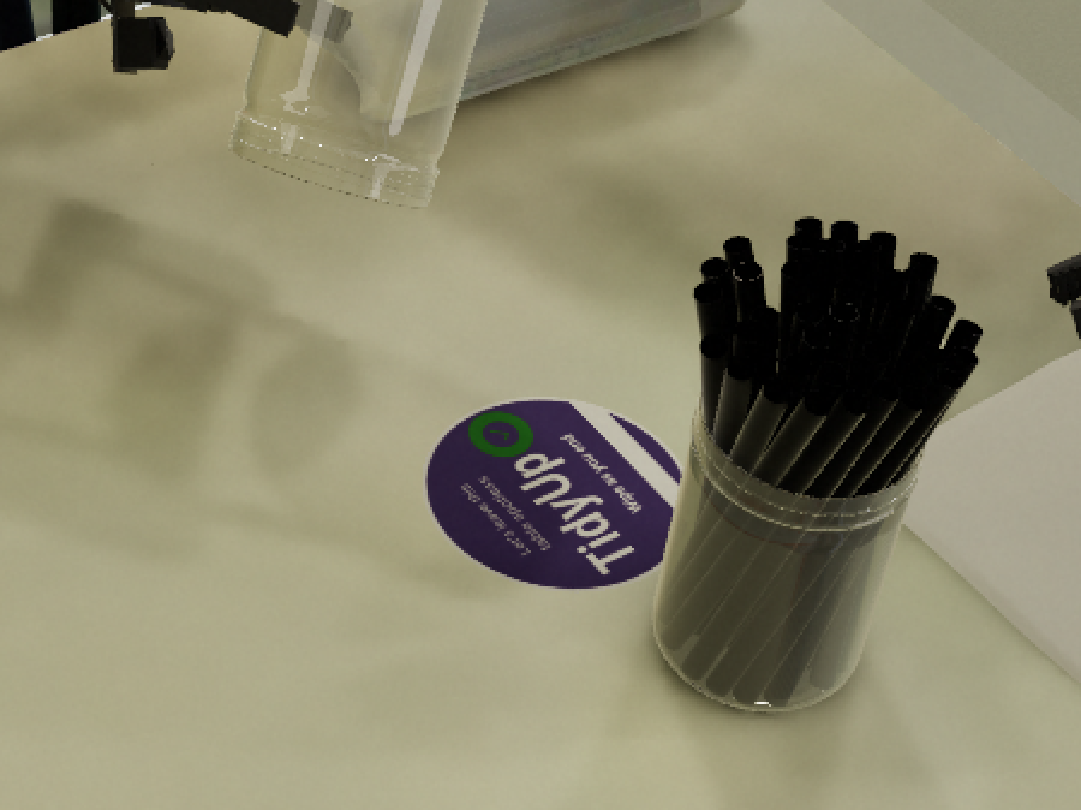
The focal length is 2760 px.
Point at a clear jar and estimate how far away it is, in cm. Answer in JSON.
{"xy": [767, 623], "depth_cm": 113.8}
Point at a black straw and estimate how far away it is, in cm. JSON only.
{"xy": [808, 412], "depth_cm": 103.9}
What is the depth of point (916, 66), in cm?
284.5
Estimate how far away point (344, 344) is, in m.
1.306
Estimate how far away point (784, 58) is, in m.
1.526
